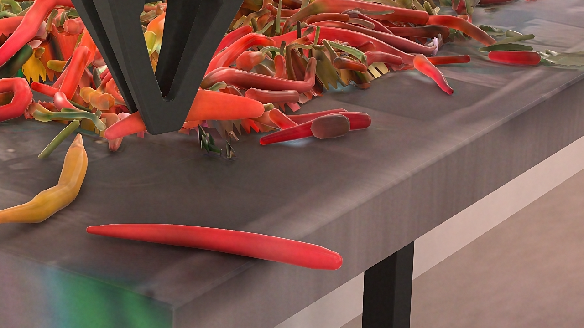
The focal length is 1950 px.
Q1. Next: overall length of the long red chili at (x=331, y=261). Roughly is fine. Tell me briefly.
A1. Approximately 0.09 metres.

